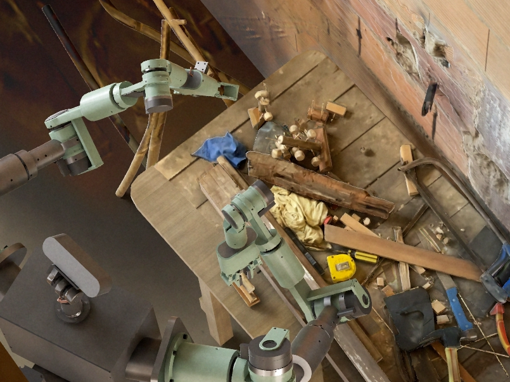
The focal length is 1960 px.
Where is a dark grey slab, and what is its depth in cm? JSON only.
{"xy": [407, 315], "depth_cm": 445.2}
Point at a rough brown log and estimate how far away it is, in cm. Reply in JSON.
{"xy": [300, 183], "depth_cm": 456.9}
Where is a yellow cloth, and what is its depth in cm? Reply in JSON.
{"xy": [293, 216], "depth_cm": 454.7}
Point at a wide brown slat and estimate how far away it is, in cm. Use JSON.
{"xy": [412, 255], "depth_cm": 451.3}
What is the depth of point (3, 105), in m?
5.69
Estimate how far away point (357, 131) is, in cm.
467.0
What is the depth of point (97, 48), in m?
5.76
